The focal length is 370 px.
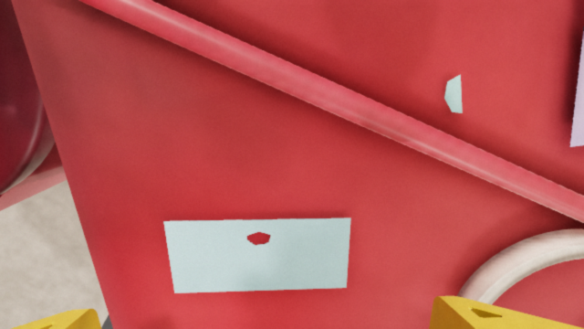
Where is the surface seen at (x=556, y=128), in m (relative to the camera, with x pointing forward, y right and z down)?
(0.115, 0.082, -0.011)

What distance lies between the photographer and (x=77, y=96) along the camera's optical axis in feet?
0.342

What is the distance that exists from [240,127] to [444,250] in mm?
83

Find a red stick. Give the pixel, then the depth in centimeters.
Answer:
[236, 48], 9.4 centimeters

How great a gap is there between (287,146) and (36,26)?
0.075m

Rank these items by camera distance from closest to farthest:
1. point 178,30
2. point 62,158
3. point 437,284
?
point 178,30
point 62,158
point 437,284

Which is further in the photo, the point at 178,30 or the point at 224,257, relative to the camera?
the point at 224,257

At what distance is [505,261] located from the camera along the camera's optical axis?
0.125 metres

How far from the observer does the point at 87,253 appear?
95.6 centimetres

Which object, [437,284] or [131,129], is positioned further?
[437,284]

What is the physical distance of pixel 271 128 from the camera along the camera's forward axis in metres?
0.110

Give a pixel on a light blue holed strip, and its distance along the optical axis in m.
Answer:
(215, 250), 0.123 m

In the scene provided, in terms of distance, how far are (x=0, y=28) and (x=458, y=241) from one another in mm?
383

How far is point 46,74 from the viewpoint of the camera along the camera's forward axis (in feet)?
0.339

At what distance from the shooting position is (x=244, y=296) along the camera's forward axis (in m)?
0.132

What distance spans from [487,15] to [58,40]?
4.59 inches

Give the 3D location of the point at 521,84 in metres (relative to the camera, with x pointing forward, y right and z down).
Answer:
(0.109, 0.068, -0.024)

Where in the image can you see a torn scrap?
(453, 103)

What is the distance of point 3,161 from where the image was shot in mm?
354

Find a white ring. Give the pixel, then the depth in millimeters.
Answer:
(538, 246), 123 millimeters

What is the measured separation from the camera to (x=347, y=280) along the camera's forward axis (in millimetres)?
132
